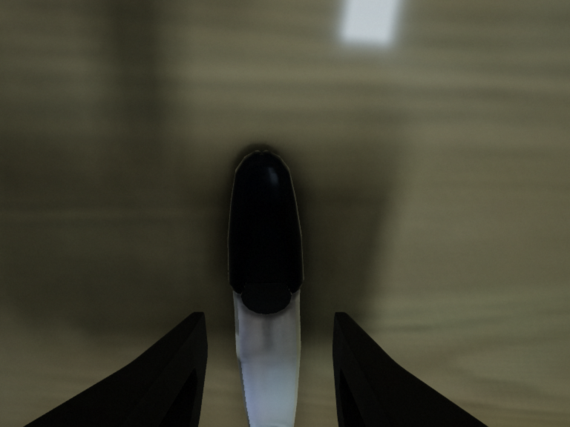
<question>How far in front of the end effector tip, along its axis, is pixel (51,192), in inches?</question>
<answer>0.3 inches</answer>
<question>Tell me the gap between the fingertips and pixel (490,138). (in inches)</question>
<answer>2.9 inches</answer>
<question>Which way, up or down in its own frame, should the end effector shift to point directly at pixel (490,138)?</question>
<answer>up</answer>
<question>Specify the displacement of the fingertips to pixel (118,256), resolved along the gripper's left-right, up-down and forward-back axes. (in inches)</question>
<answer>1.6 inches to the left / 0.7 inches up / 0.4 inches forward</answer>
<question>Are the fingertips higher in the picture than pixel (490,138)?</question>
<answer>no</answer>
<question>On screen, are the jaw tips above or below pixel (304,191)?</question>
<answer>below</answer>
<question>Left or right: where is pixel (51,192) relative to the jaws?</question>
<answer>left</answer>
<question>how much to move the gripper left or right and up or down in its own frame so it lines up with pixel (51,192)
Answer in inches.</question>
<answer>2.1 inches to the left / 1.5 inches up</answer>
